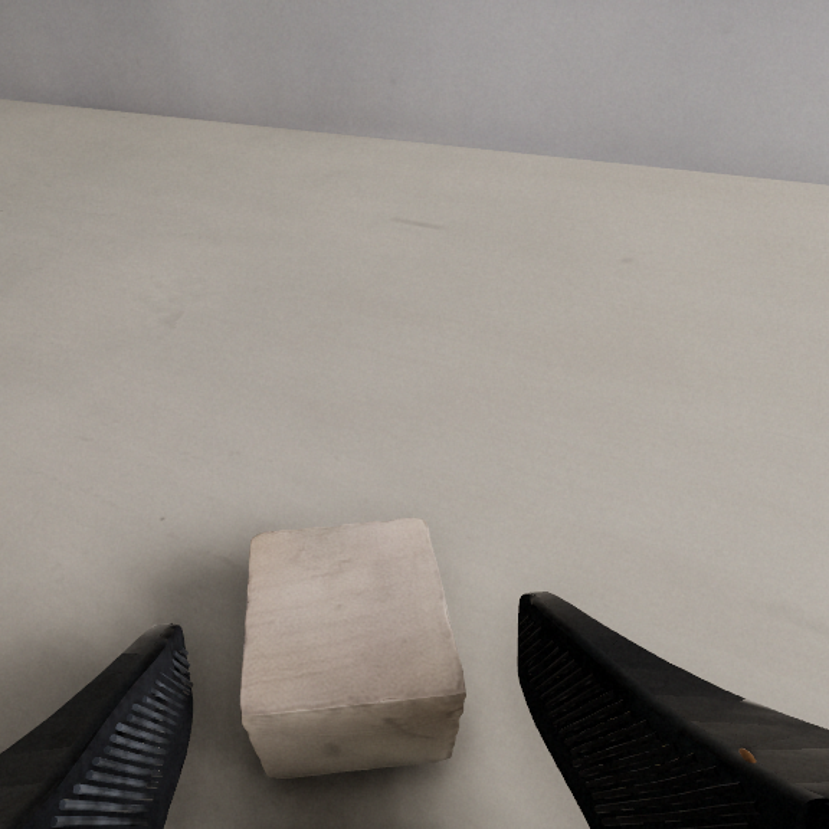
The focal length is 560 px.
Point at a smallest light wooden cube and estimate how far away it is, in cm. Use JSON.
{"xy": [308, 657], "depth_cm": 10.4}
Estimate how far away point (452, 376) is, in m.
0.23
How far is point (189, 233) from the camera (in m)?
0.34
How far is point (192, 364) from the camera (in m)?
0.24
